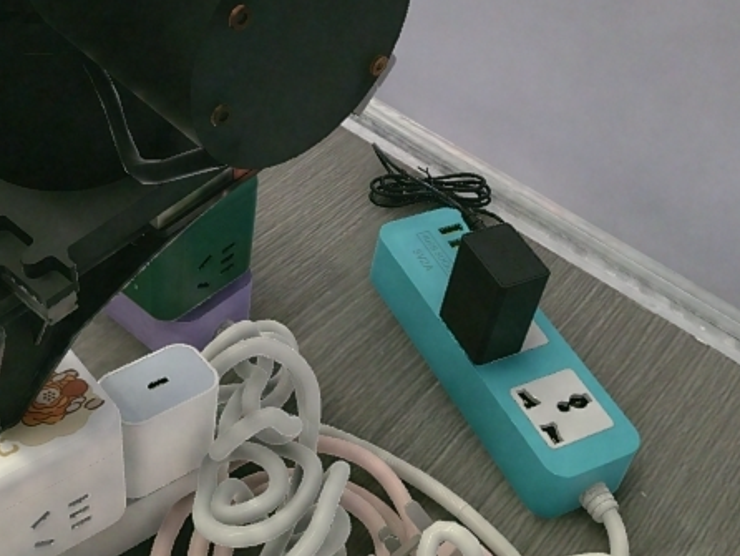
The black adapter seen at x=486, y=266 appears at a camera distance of 0.457 metres.
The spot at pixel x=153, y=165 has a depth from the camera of 0.240 metres.
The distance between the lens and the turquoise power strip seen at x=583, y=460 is 0.458 metres.
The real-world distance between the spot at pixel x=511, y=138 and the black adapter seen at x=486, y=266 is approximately 0.256 metres.
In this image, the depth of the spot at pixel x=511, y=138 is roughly 0.696 metres.
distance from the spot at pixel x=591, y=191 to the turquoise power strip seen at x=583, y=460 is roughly 0.260 metres
